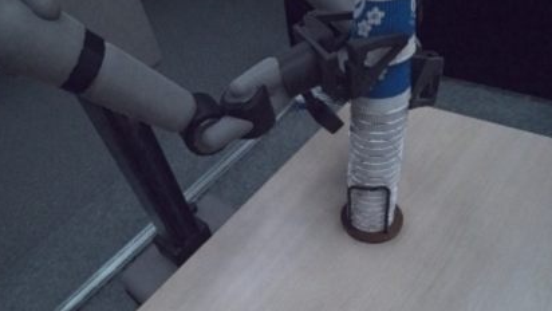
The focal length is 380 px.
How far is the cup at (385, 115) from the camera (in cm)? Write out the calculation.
Real size ≈ 7.1 cm
Endpoints: (351, 115), (406, 115)
Size in pixels = 406 - 351 = 55 px
Distance = focal length * real size / size in pixels = 380 * 7.1 / 55 = 49.1 cm
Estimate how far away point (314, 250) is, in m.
0.70
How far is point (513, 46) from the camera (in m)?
1.57
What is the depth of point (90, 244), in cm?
172.3
